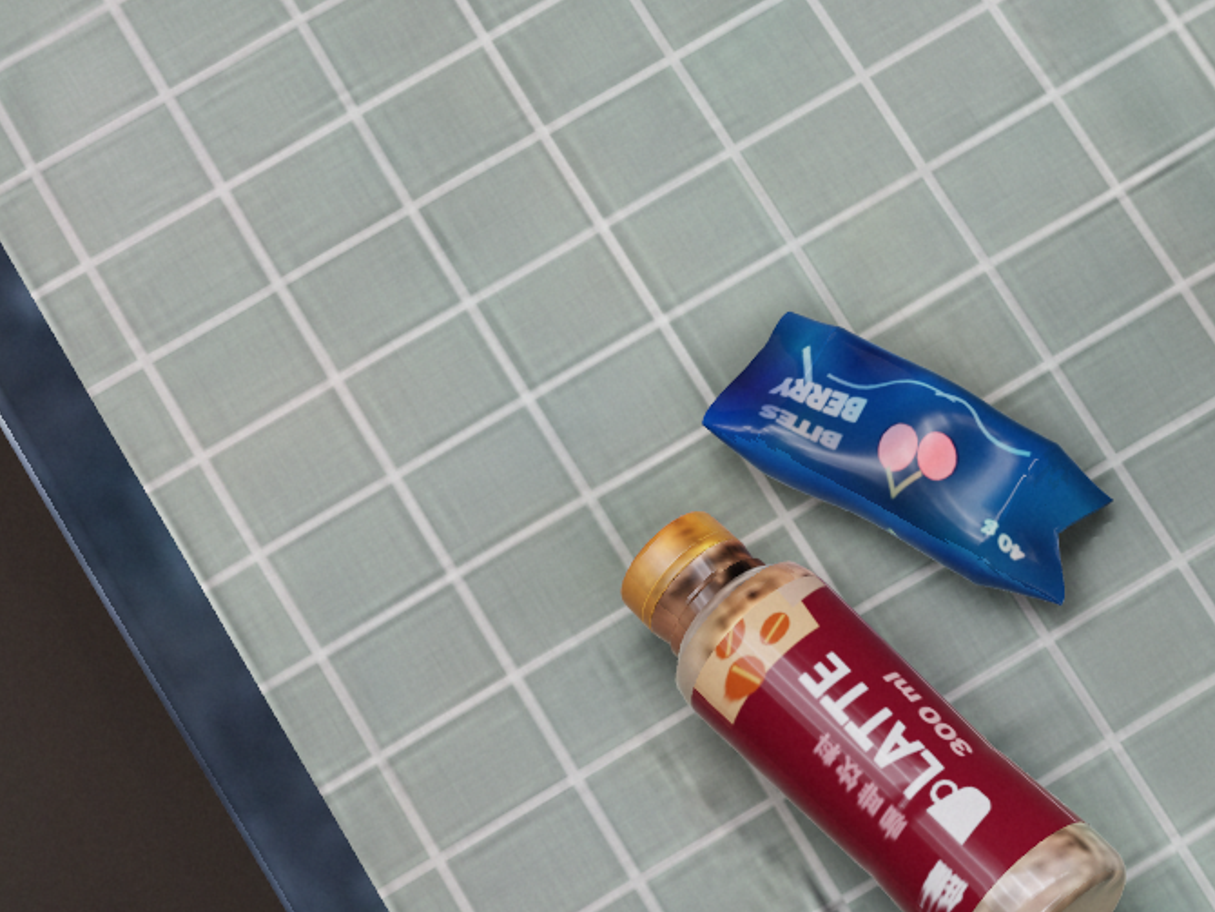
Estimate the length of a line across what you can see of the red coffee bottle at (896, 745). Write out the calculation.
Actual size ≈ 5.3 cm
Endpoints: (817, 826), (943, 698)
Size in pixels = √((943 - 817)² + (826 - 698)²) = 180 px
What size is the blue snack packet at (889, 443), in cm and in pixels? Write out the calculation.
Actual size ≈ 11.1 cm
Endpoints: (745, 368), (1059, 532)
Size in pixels = √((1059 - 745)² + (532 - 368)²) = 354 px
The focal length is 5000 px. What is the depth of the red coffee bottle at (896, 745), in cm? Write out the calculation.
Distance = focal length × actual size / size in pixels = 5000 × 5.3 / 180 = 147.2 cm
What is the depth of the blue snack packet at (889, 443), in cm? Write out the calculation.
Distance = focal length × actual size / size in pixels = 5000 × 11.1 / 354 = 156.8 cm
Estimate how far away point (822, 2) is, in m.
1.585
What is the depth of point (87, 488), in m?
1.562
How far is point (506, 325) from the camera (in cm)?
156.3
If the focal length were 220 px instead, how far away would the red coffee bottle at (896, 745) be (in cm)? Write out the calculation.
Distance = focal length × actual size / size in pixels = 220 × 5.3 / 180 = 6.5 cm
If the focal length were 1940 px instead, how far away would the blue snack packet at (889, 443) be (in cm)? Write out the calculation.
Distance = focal length × actual size / size in pixels = 1940 × 11.1 / 354 = 60.8 cm
